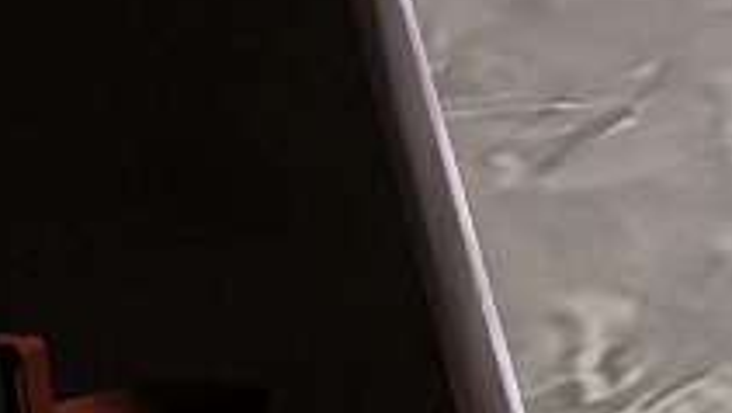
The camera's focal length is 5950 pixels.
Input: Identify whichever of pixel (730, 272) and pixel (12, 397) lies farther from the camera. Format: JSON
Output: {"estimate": "pixel (12, 397)"}
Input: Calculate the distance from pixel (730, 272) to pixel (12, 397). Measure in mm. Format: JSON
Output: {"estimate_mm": 182}
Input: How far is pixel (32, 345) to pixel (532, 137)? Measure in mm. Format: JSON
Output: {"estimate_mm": 139}
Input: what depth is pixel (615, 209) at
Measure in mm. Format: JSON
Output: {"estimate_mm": 881}
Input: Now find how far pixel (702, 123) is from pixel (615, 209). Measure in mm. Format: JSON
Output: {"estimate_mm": 27}
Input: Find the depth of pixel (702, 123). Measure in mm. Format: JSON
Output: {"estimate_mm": 900}
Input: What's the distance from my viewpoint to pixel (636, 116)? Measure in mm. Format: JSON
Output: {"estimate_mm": 903}
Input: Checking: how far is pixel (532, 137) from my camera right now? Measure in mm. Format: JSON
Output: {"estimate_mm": 900}
